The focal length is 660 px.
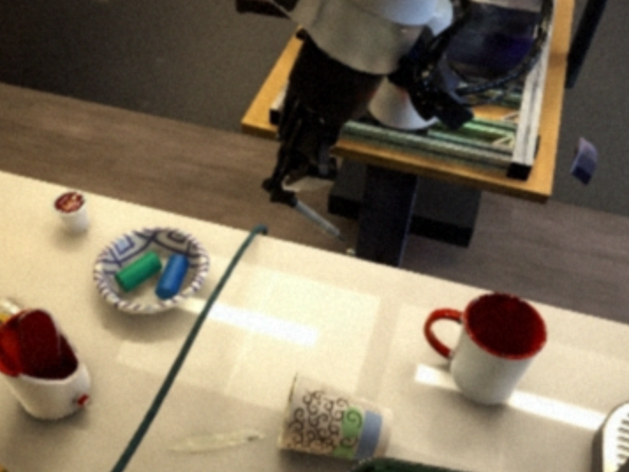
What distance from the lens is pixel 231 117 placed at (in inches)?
99.43

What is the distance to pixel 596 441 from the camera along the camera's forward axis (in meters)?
0.755

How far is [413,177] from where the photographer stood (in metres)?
1.358

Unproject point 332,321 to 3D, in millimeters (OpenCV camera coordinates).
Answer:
(23, 112, 867)

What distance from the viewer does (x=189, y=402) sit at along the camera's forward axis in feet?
2.557

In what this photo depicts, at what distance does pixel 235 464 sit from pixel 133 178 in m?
1.695

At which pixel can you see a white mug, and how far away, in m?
(492, 377), 0.749 m

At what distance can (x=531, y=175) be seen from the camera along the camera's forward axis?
1.257 m

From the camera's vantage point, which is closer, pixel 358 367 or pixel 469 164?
pixel 358 367

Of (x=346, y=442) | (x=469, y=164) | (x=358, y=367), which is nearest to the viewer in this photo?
(x=346, y=442)

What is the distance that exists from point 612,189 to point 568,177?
148mm

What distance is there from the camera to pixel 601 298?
6.607 ft

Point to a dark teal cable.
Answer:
[162, 393]

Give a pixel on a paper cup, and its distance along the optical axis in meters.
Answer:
[346,421], 0.700 meters

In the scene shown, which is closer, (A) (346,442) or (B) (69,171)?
(A) (346,442)

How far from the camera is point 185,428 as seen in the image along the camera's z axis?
0.757 m

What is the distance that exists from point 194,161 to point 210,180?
0.390ft

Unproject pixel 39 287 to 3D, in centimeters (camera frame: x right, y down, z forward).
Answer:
(-37.3, 7.0, 88.0)

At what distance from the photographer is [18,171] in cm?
227.3

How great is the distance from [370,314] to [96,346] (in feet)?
1.168
